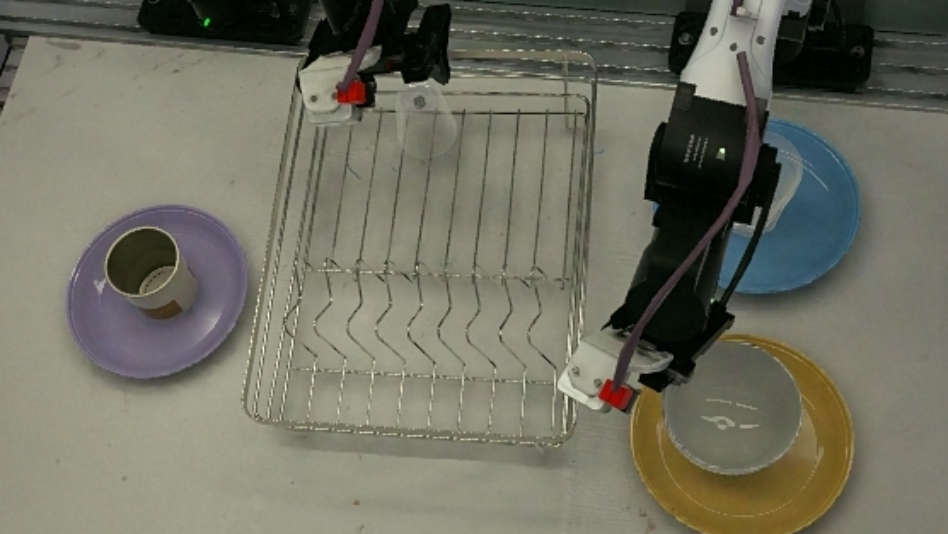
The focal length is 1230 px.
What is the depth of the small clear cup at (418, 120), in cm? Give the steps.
True size ≈ 5.7 cm
Edges: (397, 125), (451, 113)
Size in the image = sqrt((451 - 397)^2 + (125 - 113)^2) = 55 px
Distance from the camera = focal length * true size / size in the image = 1230 * 5.7 / 55 = 127.5 cm
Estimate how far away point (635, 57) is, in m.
1.316
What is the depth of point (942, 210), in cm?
119.7
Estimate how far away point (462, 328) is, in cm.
123.0
